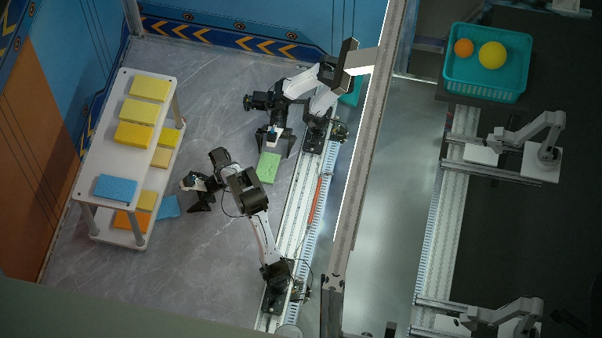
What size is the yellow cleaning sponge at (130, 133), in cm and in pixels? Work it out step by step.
Real size ~ 11.5 cm
Edge pixels: (116, 131), (151, 138)
Size in the image = sqrt((151 - 116)**2 + (138 - 131)**2) = 36 px
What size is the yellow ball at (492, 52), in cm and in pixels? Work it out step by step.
Real size ~ 9.6 cm
Edge pixels: (492, 41), (492, 68)
Size in the image = 68 - 41 = 27 px
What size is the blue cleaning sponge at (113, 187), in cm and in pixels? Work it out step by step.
Real size ~ 12.2 cm
Edge pixels: (96, 184), (134, 192)
Size in the image = sqrt((134 - 96)**2 + (192 - 184)**2) = 39 px
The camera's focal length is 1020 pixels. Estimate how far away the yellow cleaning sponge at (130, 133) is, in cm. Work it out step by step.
Depth = focal length * real size / size in the image = 1020 * 11.5 / 36 = 325.8 cm
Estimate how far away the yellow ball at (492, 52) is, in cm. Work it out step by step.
Depth = focal length * real size / size in the image = 1020 * 9.6 / 27 = 362.7 cm
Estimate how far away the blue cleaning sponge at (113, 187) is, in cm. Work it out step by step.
Depth = focal length * real size / size in the image = 1020 * 12.2 / 39 = 319.1 cm
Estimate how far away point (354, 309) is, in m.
3.328
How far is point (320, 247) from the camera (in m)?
3.432
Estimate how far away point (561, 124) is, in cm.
325.2
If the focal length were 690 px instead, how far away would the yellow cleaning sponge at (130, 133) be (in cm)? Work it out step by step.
Depth = focal length * real size / size in the image = 690 * 11.5 / 36 = 220.4 cm
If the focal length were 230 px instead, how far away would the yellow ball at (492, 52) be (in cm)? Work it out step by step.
Depth = focal length * real size / size in the image = 230 * 9.6 / 27 = 81.8 cm
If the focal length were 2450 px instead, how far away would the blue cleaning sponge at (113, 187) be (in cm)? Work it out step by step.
Depth = focal length * real size / size in the image = 2450 * 12.2 / 39 = 766.4 cm
